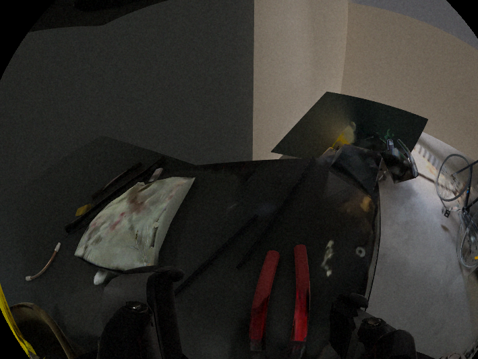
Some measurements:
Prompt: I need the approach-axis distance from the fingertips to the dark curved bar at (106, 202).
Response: 5.7 inches

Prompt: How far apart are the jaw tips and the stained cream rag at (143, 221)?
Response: 6.5 inches

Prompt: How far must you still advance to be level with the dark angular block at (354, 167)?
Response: 7.0 inches

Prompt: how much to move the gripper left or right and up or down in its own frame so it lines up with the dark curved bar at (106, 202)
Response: 9.4 inches to the left, then 3.0 inches up

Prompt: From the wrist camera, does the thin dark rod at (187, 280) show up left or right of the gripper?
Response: Left

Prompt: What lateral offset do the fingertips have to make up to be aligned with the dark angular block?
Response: 6.9 inches to the right

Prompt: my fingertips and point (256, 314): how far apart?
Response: 2.3 inches

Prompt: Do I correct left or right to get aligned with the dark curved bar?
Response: Left

